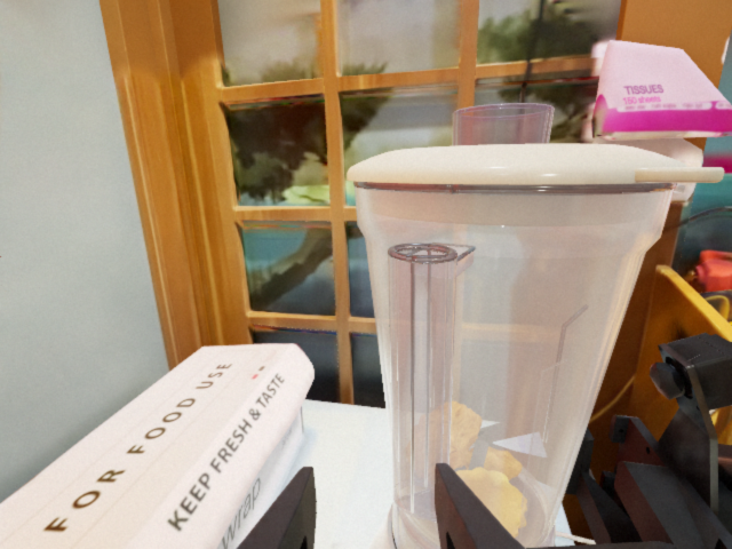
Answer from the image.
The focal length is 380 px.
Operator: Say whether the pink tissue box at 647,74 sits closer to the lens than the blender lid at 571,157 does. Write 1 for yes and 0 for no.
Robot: 0
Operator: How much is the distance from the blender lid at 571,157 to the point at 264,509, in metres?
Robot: 0.464 metres
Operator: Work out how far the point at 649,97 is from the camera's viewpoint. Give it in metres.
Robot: 0.404 metres
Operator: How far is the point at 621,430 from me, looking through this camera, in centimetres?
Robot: 24.7 centimetres
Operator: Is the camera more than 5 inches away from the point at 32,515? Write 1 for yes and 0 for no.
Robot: 1
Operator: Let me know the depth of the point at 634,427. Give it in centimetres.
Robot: 23.6 centimetres
